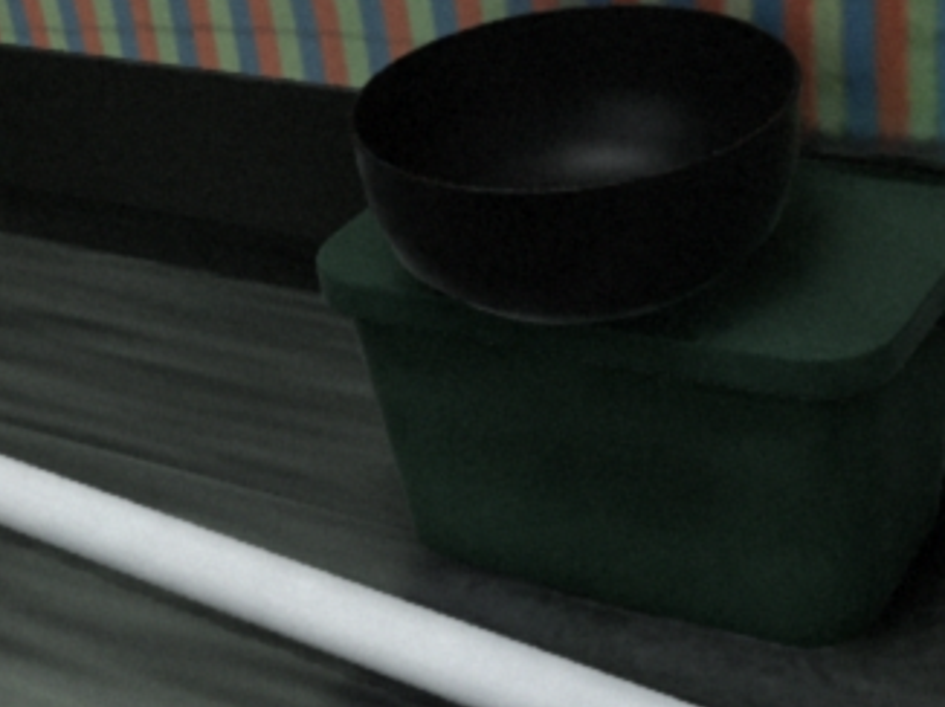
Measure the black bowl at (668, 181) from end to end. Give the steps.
Real size ≈ 16.7 cm
Opposite edges: (365, 186), (800, 142)
Apparent size = √((800 − 365)² + (186 − 142)²) = 437 px
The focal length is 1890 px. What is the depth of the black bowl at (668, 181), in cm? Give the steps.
Distance = focal length × real size ÷ apparent size = 1890 × 16.7 ÷ 437 = 72.2 cm
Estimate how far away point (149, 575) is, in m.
0.869
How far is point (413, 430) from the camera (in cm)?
84.5
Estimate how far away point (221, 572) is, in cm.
84.2
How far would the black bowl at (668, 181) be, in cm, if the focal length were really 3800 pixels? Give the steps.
Distance = focal length × real size ÷ apparent size = 3800 × 16.7 ÷ 437 = 145.2 cm
